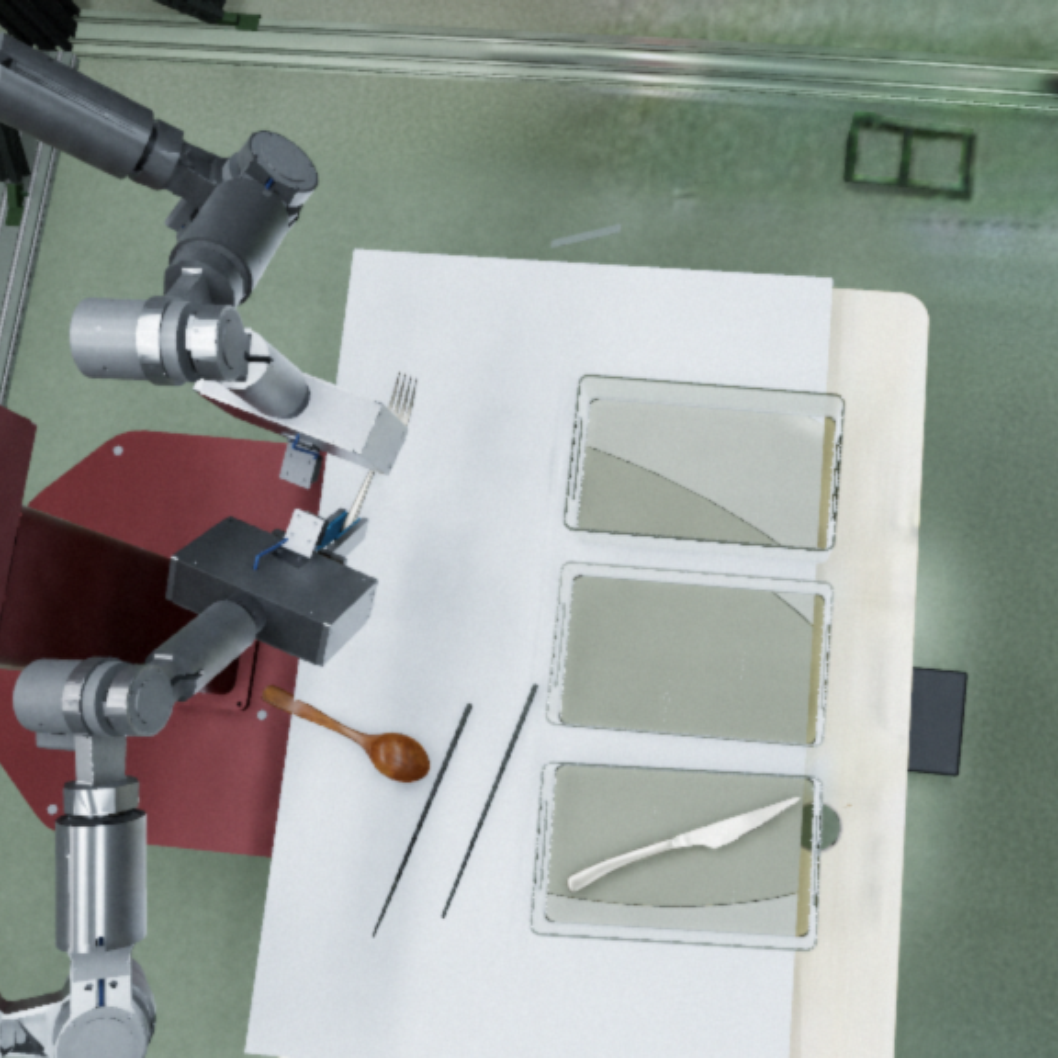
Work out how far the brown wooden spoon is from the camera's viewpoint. Approx. 1.26m
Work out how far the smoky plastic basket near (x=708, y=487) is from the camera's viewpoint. Approx. 1.29m
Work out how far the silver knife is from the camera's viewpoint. Approx. 1.23m
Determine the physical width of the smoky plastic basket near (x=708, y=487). Approx. 0.16m
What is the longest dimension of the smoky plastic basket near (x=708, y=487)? Approx. 0.27m
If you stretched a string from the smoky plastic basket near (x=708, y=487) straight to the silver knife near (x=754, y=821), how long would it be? Approx. 0.33m
